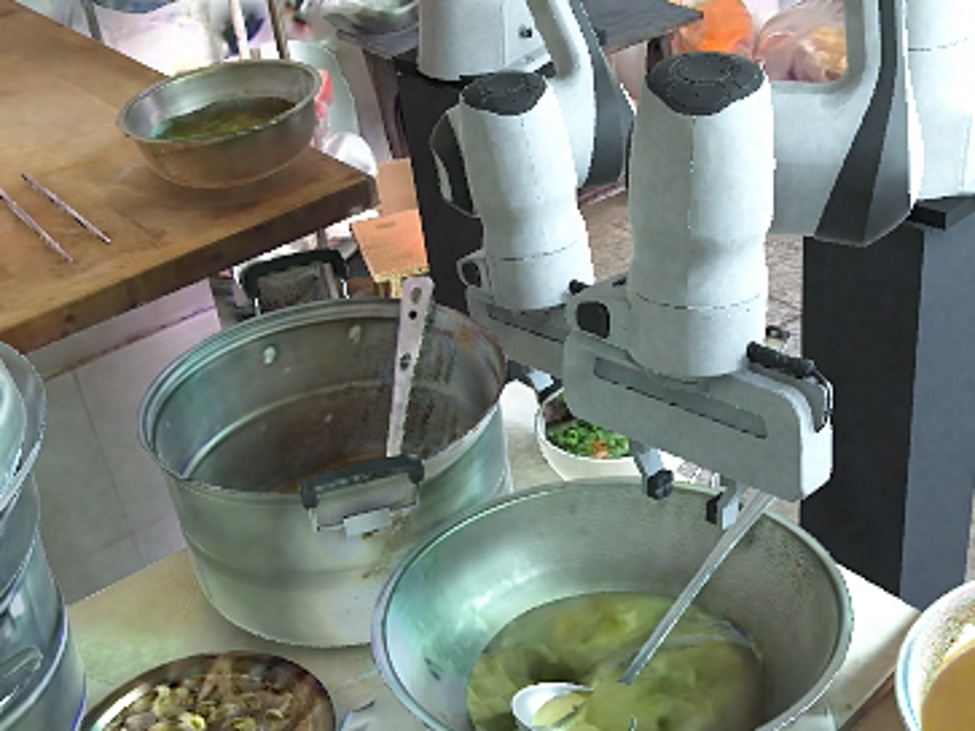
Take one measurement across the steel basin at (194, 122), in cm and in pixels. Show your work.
True size: about 19.6 cm
Opposite edges: (134, 139), (316, 109)
Size in pixels = sqrt((316 - 134)^2 + (139 - 109)^2) = 184 px
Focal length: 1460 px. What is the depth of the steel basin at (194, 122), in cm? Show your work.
Distance = focal length * true size / size in pixels = 1460 * 19.6 / 184 = 155.5 cm
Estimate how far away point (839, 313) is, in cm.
147.1
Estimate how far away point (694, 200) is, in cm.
84.3
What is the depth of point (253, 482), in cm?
131.5
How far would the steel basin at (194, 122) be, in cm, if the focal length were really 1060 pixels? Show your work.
Distance = focal length * true size / size in pixels = 1060 * 19.6 / 184 = 112.9 cm
